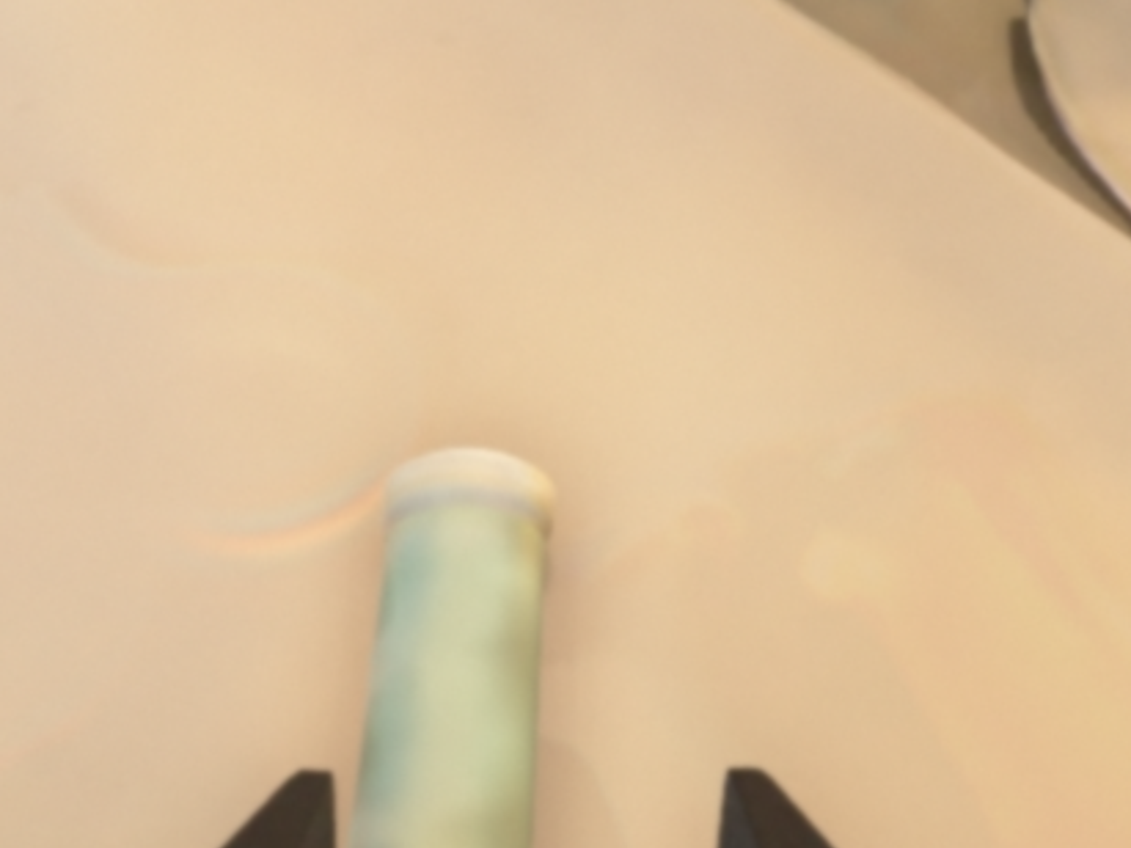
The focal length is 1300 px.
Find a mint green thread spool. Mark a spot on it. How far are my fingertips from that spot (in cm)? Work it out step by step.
Where the fingertips would meet: pixel (525, 831), depth ≈ 10.5 cm
Mint green thread spool: pixel (471, 706), depth ≈ 11.5 cm
Ahead = object depth - fingertip depth = 11.5 - 10.5 = 1.0 cm
Right of the fingertips ≈ -0.5 cm
Down from the fingertips ≈ -0.7 cm
Total distance = √(ahead² + right² + down²) = √(1.0² + (-0.5)² + (-0.7)²) = 1.3 cm
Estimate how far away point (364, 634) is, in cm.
13.7
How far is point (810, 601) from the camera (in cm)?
14.0
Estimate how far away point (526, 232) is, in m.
0.173
